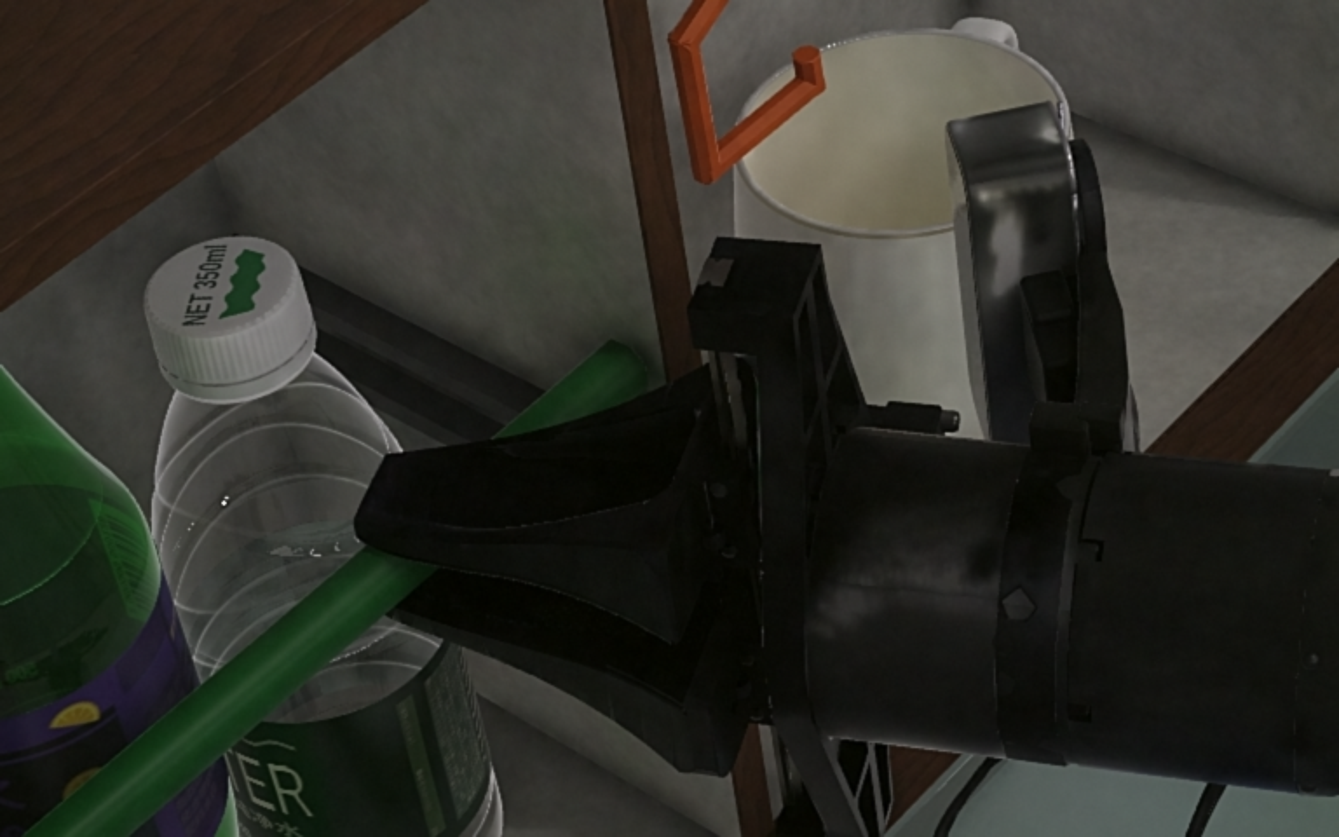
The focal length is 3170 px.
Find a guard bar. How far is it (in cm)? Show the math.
Location: (278, 675)
Edges: (209, 677), (253, 728)
Size in pixels = √((253 − 209)² + (728 − 677)²) = 67 px
Actual size ≈ 1.2 cm
Depth = focal length × actual size ÷ size in pixels = 3170 × 1.2 ÷ 67 = 56.8 cm
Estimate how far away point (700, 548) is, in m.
0.568
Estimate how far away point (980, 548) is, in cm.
54.8
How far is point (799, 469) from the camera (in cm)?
54.1
